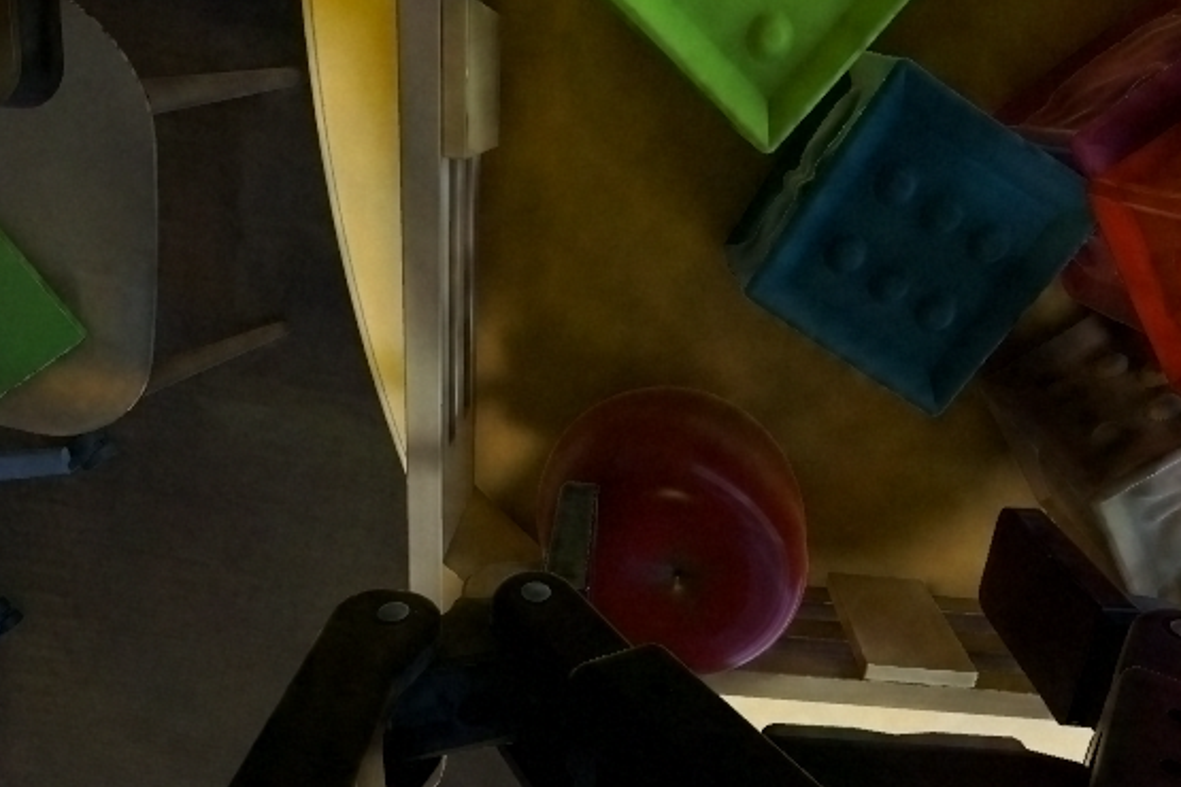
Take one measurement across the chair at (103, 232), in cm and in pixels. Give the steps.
True span: about 40.1 cm
Edge pixels: (90, 431), (117, 44)
Span in pixels = sqrt((117 - 90)^2 + (431 - 44)^2) = 388 px
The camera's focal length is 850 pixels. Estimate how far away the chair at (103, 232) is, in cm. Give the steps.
Distance from the camera = focal length * true span / span in pixels = 850 * 40.1 / 388 = 87.8 cm
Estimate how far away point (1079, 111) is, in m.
0.19
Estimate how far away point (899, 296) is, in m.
0.19
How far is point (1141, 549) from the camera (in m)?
0.21
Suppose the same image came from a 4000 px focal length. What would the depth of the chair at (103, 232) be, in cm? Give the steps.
Distance from the camera = focal length * true span / span in pixels = 4000 * 40.1 / 388 = 413.4 cm
